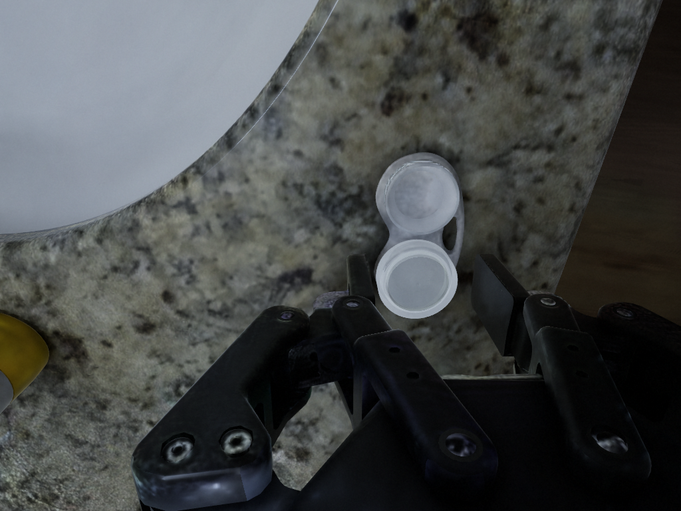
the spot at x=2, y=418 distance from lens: 8.4 in.
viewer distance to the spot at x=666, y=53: 36.9 in.
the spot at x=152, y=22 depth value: 10.0 in.
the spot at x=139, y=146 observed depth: 9.7 in.
